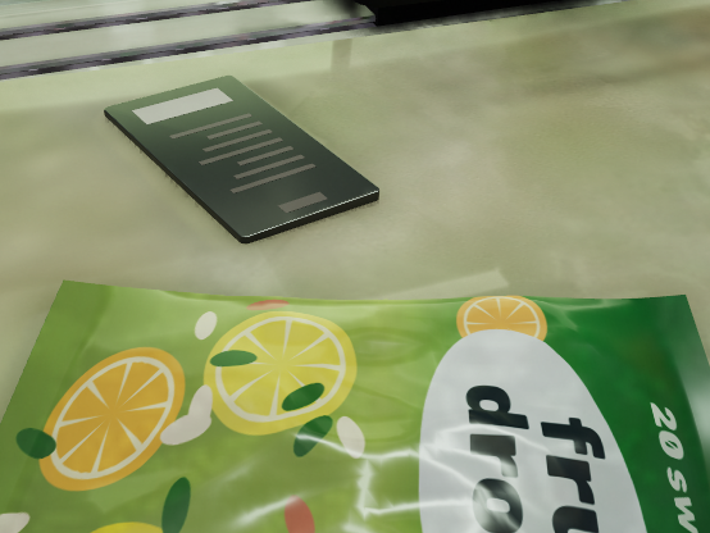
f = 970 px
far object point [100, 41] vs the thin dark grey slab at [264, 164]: Point [100, 41].
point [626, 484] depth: 18.4 cm.
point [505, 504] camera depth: 17.3 cm.
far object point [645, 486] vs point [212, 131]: Point [212, 131].
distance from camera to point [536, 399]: 19.6 cm.
